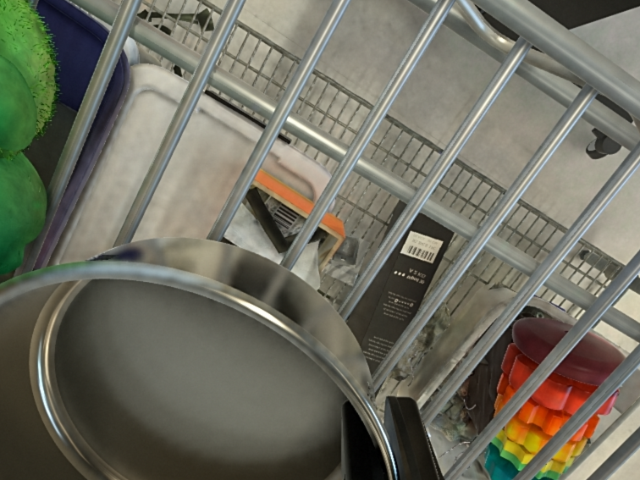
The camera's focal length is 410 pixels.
more distant: the spot at pixel (411, 245) or the spot at pixel (110, 300): the spot at pixel (411, 245)
the spot at pixel (388, 236) depth estimate: 10.8 cm
the spot at pixel (240, 206) z-depth: 49.1 cm
